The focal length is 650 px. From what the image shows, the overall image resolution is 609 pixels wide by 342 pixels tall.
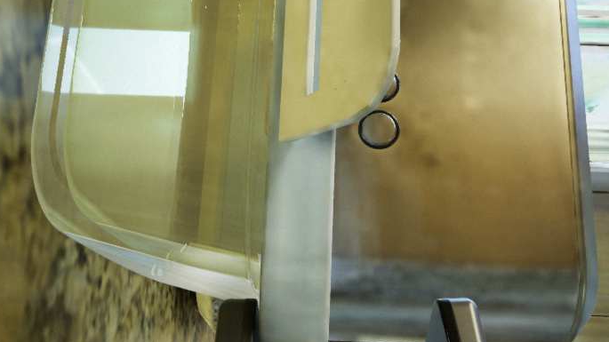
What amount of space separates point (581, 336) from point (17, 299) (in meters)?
1.989

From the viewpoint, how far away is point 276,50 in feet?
0.386

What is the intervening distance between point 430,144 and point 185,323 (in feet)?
0.506

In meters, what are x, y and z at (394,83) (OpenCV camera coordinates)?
(0.043, -0.043, 0.317)

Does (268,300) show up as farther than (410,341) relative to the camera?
No

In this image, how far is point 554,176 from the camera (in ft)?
0.998

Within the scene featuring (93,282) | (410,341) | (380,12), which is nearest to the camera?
(380,12)

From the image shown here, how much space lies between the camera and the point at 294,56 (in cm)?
11.4

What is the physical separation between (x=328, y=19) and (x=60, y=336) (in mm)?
118

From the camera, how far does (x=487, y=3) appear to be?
0.330 metres

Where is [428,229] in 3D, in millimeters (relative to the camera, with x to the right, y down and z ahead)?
(56, 27, 298)

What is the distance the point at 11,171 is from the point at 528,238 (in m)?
0.227

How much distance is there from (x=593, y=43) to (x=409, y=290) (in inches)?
41.24

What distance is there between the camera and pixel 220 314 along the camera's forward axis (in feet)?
0.376

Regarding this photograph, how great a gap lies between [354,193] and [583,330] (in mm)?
1815

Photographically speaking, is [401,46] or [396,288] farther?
[401,46]

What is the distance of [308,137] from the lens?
0.114 meters

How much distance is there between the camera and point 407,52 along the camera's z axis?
323 millimetres

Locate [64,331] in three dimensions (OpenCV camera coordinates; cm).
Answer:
(-6.5, 4.3, 17.7)

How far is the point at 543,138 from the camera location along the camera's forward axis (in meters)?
0.310

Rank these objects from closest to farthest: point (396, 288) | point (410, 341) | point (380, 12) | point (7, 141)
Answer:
point (380, 12) < point (7, 141) < point (396, 288) < point (410, 341)

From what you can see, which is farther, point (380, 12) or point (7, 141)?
point (7, 141)

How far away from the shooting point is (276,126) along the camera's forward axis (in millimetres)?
114
